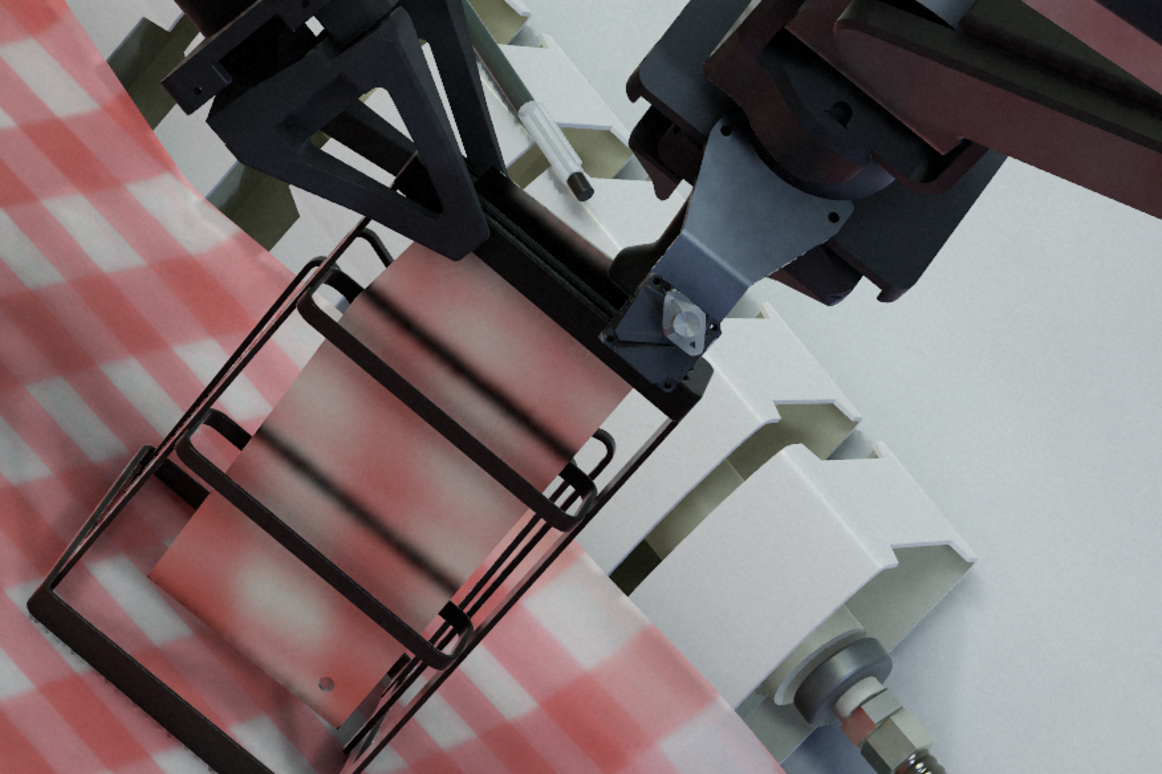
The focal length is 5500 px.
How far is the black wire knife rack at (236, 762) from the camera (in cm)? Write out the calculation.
Real span ≈ 12.1 cm
Edges: (226, 361), (508, 610)
Span in the image = √((508 − 226)² + (610 − 361)²) = 376 px
Distance from the camera = focal length × real span ÷ span in the image = 5500 × 12.1 ÷ 376 = 177.0 cm
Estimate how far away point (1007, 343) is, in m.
2.016
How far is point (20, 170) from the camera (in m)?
1.999
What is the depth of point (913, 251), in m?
1.602
